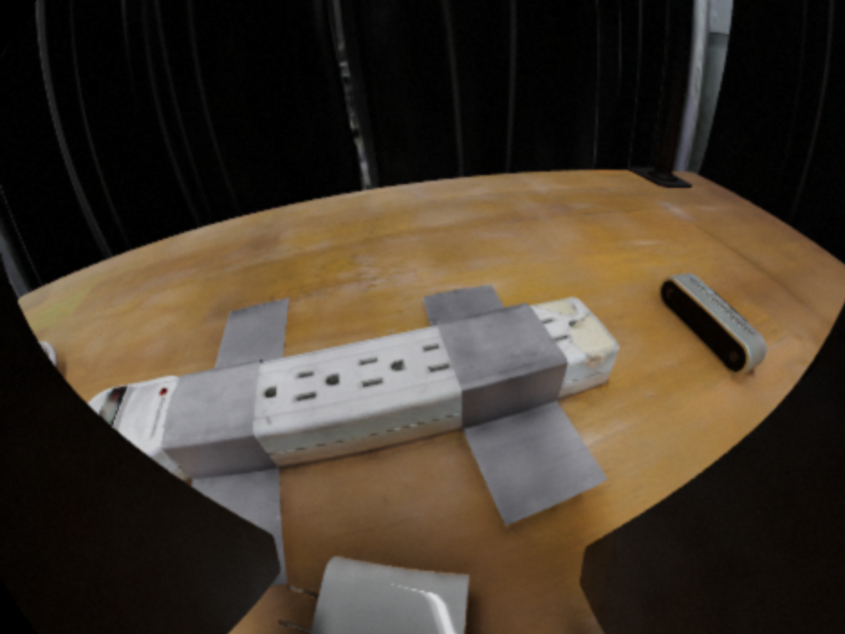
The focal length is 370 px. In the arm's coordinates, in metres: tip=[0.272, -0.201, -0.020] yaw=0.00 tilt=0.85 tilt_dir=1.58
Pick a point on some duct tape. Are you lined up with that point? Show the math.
Duct tape: at (529, 365)
Where the gripper would land if lowered vertically: (432, 586)
Gap right in the image ≈ 0.037 m
Gap up in the image ≈ 0.084 m
Image right, in the arm's axes = (cos(yaw), sin(yaw)) = (cos(0.00), sin(0.00)) = (1.000, 0.000)
Image up, in the arm's axes = (-sin(yaw), cos(yaw)) = (0.000, 1.000)
Move = gap right × image right + gap up × image up = 0.037 × (1.000, 0.000) + 0.084 × (0.000, 1.000) = (0.037, 0.084) m
Target = tip + move = (0.272, -0.201) + (0.037, 0.084) = (0.309, -0.117) m
Length of the move = √(0.037² + 0.084²) = 0.092 m
Lined up (within 0.02 m)? 0.092 ≥ 0.02, so no
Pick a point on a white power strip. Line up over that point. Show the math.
White power strip: at (374, 400)
Where the gripper would land if lowered vertically: (432, 586)
Gap right in the image ≈ -0.025 m
Gap up in the image ≈ 0.068 m
Image right, in the arm's axes = (cos(yaw), sin(yaw)) = (cos(0.00), sin(0.00)) = (1.000, 0.000)
Image up, in the arm's axes = (-sin(yaw), cos(yaw)) = (0.000, 1.000)
Move = gap right × image right + gap up × image up = -0.025 × (1.000, 0.000) + 0.068 × (0.000, 1.000) = (-0.025, 0.068) m
Target = tip + move = (0.272, -0.201) + (-0.025, 0.068) = (0.247, -0.133) m
Length of the move = √((-0.025)² + 0.068²) = 0.072 m
Already lined up (within 0.02 m)? 0.072 ≥ 0.02, so no
